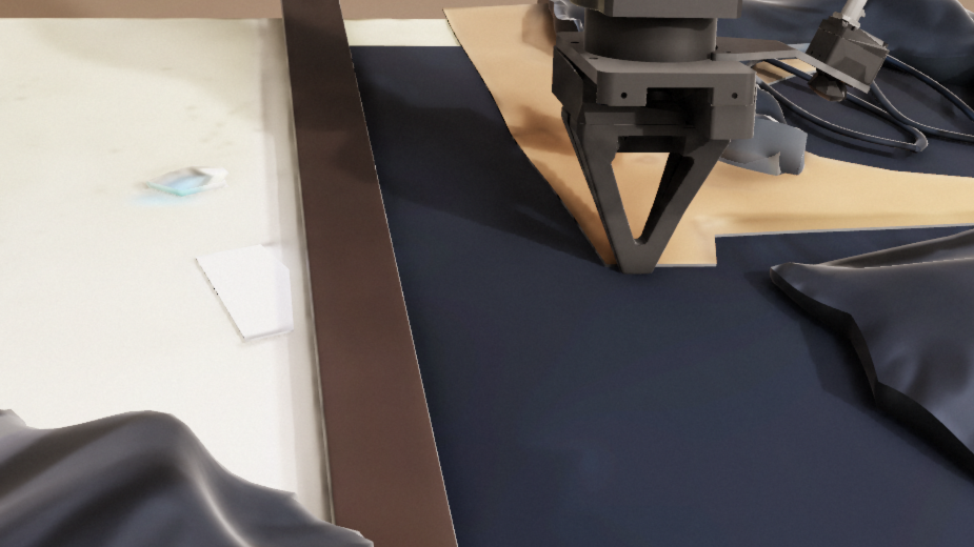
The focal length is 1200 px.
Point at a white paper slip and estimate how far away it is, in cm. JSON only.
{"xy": [257, 307], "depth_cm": 49.0}
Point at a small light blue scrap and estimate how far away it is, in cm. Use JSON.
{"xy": [198, 179], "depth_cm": 56.7}
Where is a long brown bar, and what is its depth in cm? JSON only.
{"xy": [397, 487], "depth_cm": 39.3}
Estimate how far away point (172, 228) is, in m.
0.542
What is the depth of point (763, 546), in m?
0.399
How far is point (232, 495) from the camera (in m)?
0.270
